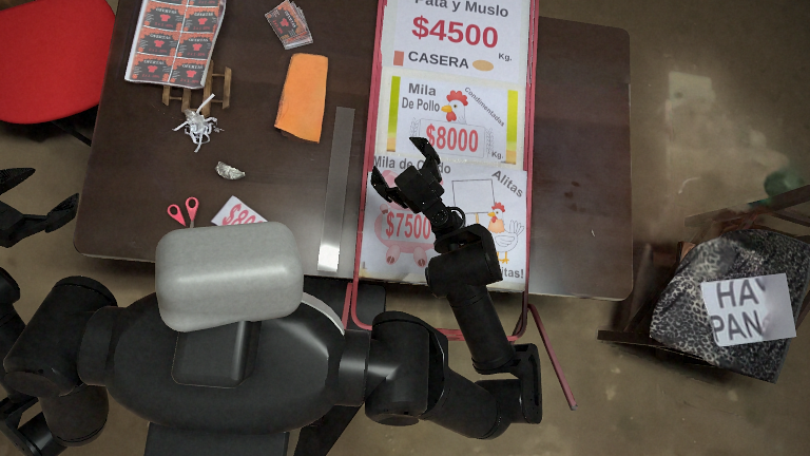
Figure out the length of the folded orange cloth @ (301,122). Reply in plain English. The longest measurement of the folded orange cloth @ (301,122) is around 0.24 m.
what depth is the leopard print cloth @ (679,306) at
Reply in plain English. Seen from the camera, the leopard print cloth @ (679,306) lies at a depth of 1.65 m.
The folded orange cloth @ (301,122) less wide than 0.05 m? no
